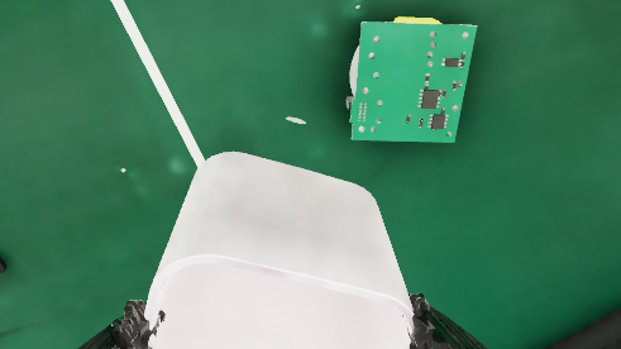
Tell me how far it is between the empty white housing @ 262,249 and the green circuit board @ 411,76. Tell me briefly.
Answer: Roughly 97 millimetres in a straight line.
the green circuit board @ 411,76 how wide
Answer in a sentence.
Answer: That'd be about 38 millimetres.
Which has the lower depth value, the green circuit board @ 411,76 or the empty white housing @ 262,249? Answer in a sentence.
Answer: That would be the empty white housing.
